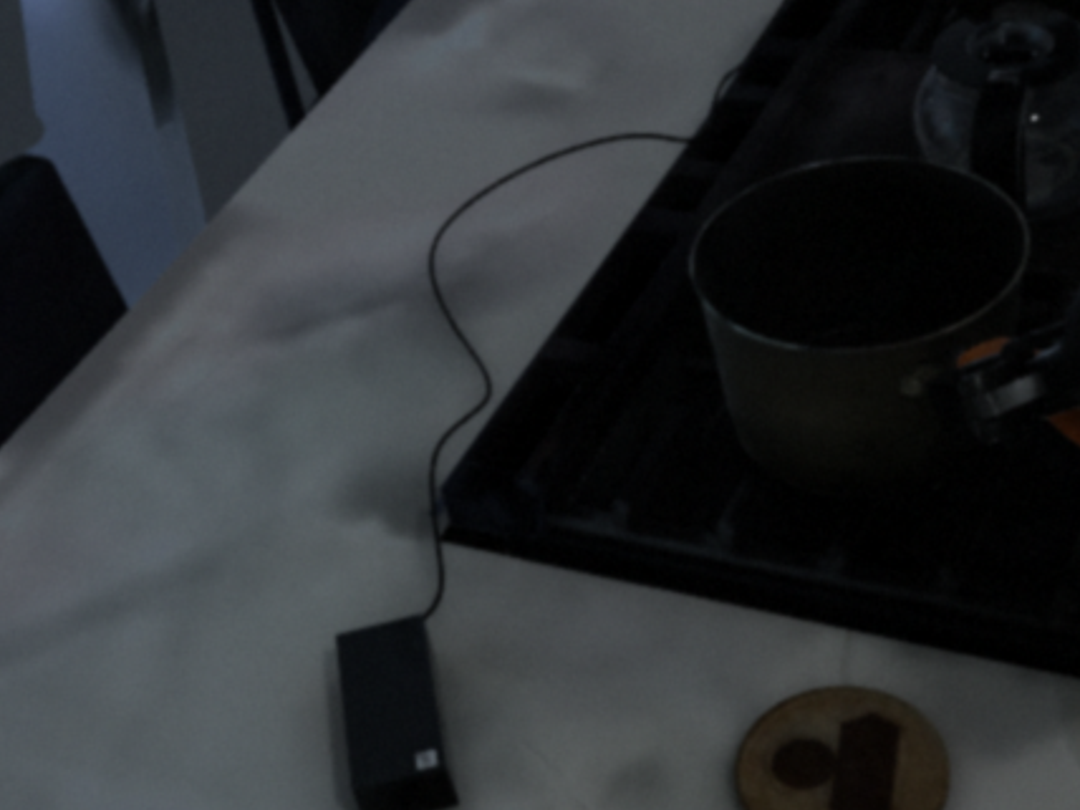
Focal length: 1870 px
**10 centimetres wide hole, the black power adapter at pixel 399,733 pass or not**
Yes.

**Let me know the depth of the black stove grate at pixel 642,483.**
Approx. 102.6 centimetres.

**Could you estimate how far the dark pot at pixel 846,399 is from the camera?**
Approx. 92.4 centimetres.

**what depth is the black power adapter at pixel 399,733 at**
Approx. 92.2 centimetres.

